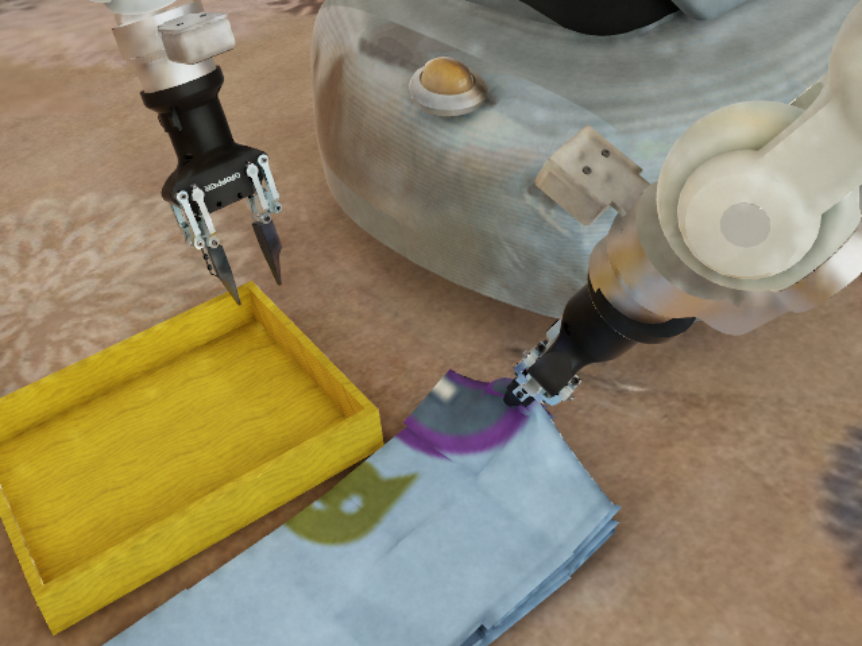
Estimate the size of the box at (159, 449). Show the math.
Physical span ≈ 28.8 cm
Edges: (4, 527), (333, 363)
Apparent span = √((333 - 4)² + (527 - 363)²) = 368 px
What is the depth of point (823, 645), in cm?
63.1
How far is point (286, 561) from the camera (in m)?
0.726
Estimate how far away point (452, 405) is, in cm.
79.3
